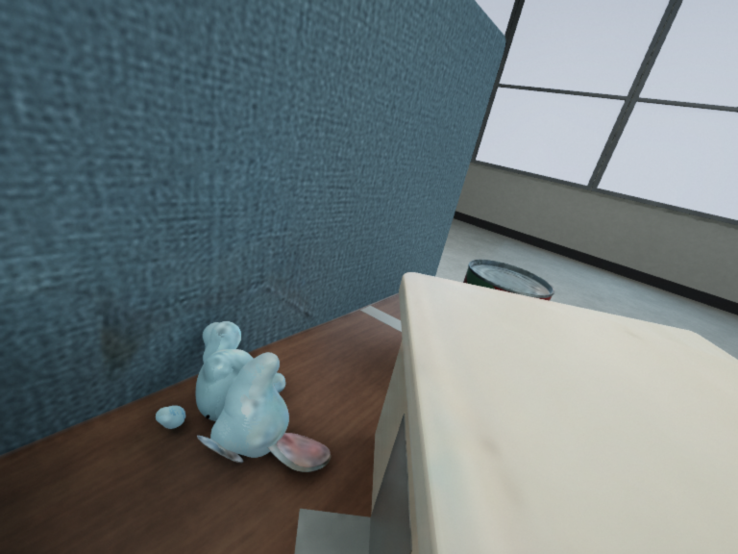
Pick the nearer of the surface at [379, 186] and the surface at [374, 395].

the surface at [374, 395]

How far from the camera would you say the blue plush toy located at [238, 387] is (m)?

0.16 m

Compute the depth of the surface at [35, 239] in camera coordinates. Use m.

0.13 m

Of the surface at [121, 495] and the surface at [542, 385], which sits deeper in the scene?

the surface at [121, 495]

What is the depth separation between the surface at [71, 33] and the surface at [328, 106], the farther of the two (m)?

0.10 m

